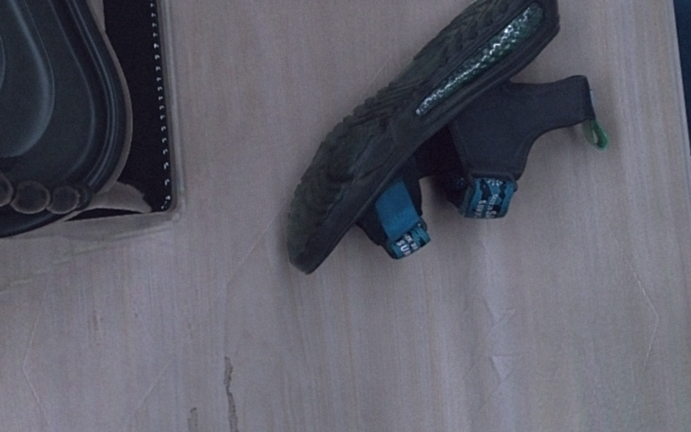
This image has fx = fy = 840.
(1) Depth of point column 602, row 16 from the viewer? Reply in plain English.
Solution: The camera is 458 millimetres from point column 602, row 16.
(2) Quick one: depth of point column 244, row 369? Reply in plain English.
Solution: I'd say 476 millimetres.
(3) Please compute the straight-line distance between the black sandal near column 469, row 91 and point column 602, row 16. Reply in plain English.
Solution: Somewhere around 107 millimetres.
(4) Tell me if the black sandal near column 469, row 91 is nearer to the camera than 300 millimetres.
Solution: no
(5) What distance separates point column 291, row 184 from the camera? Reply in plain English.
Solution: Around 476 millimetres.
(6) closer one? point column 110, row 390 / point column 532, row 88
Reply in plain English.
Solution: It's point column 532, row 88.
